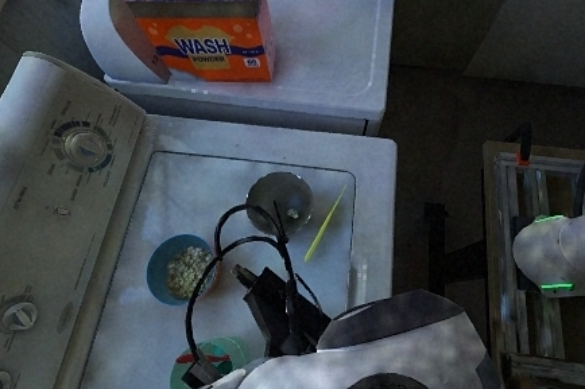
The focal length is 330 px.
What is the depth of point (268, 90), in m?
0.749
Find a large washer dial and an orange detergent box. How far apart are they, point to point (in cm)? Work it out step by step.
Large washer dial: at (82, 140), depth ≈ 57.4 cm
Orange detergent box: at (183, 3), depth ≈ 56.4 cm
Offset in the image plane ≈ 29.6 cm
Depth offset = 57.4 − 56.4 = 1.0 cm
Straight-line distance = √(offset in the image plane² + depth offset²) = √(29.6² + 1.0²) = 29.6 cm
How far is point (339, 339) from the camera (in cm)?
20.7
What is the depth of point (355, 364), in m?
0.156
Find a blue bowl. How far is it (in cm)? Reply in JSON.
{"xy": [170, 245], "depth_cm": 59.0}
